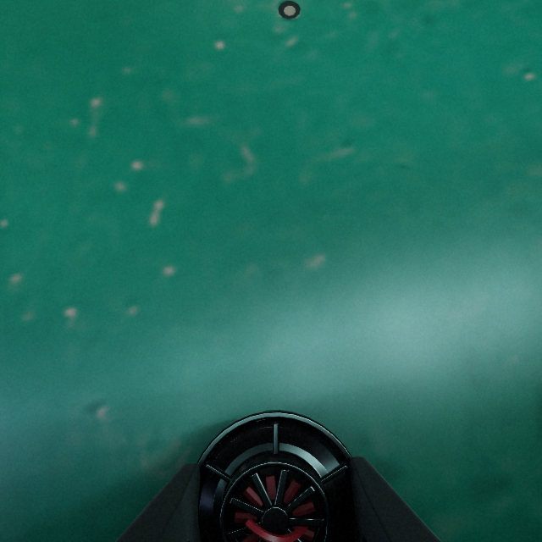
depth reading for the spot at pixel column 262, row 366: 0.141 m.
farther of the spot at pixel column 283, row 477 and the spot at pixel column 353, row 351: The spot at pixel column 353, row 351.
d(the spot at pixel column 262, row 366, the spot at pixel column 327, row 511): 0.059 m.
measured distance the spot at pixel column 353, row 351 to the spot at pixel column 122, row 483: 0.080 m.
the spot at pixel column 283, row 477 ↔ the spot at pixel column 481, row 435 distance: 0.077 m.
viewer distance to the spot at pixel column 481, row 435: 0.136 m.
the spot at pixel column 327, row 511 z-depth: 0.086 m.
